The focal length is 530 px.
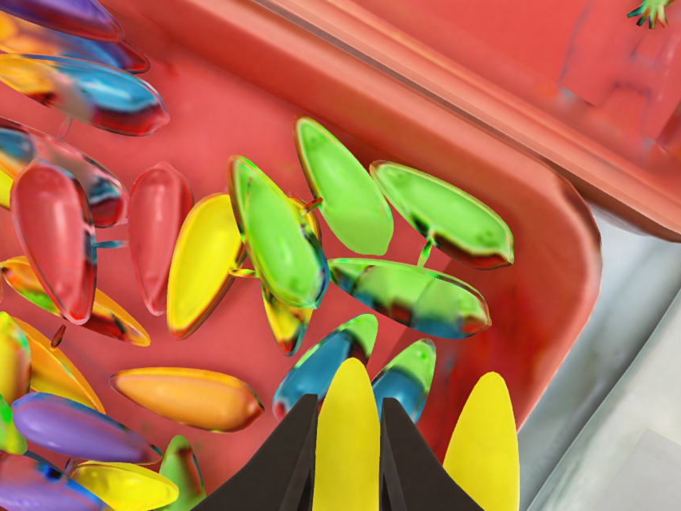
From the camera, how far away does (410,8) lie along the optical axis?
0.539ft

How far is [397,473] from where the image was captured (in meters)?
0.08

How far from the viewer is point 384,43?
12.5 cm

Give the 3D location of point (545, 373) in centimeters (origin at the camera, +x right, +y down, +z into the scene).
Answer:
(5.3, 3.0, 13.3)

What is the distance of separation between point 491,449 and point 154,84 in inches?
5.83

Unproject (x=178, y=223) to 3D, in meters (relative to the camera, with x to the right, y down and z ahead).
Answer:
(-0.054, -0.011, 0.177)

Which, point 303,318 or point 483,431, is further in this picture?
point 303,318

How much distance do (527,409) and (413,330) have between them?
0.05m

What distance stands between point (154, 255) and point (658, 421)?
197 mm

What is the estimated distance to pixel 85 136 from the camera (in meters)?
0.18

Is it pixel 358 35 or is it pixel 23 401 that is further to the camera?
pixel 23 401

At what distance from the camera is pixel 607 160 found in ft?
0.42

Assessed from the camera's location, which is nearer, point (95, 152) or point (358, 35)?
point (358, 35)

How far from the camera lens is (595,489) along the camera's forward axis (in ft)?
0.68

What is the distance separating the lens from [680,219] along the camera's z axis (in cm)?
12.3

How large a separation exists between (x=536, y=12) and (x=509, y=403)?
12.2 cm

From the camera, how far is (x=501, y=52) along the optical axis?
163mm
